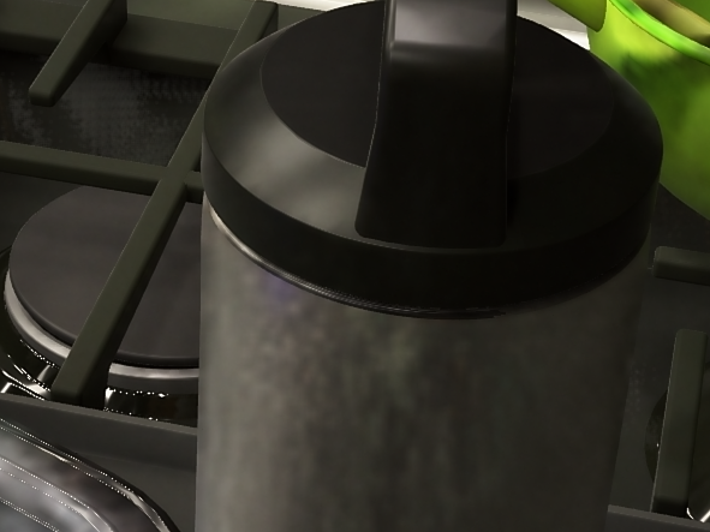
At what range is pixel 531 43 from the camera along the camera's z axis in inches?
14.35

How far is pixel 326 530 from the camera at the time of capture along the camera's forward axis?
0.358m

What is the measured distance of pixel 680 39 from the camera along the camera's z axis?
2.091ft

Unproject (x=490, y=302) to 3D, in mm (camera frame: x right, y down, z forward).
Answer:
(21, 5, 331)

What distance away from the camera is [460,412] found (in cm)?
34.1

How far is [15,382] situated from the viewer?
70.0cm

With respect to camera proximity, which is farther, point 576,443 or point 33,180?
point 33,180

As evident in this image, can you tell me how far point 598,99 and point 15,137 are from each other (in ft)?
1.696

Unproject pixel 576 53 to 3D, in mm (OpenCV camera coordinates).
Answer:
(37, -35, 363)

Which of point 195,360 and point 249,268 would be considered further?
point 195,360

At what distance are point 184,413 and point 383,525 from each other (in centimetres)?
33.8

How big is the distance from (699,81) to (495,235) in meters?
0.328

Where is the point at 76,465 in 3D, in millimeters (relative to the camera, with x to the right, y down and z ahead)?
(-65, 47, 512)

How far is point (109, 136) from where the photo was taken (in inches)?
32.77

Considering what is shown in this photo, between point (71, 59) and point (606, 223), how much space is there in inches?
18.10

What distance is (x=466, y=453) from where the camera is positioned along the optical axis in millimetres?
346

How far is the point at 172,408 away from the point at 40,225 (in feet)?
0.303

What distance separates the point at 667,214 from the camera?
80.3 centimetres

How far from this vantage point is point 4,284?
732mm

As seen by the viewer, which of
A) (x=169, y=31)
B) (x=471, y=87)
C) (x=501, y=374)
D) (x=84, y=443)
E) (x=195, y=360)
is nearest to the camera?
(x=471, y=87)

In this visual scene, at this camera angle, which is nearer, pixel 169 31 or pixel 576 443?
pixel 576 443

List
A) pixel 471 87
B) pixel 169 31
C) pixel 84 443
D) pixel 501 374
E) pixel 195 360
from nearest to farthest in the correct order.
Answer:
pixel 471 87
pixel 501 374
pixel 84 443
pixel 195 360
pixel 169 31
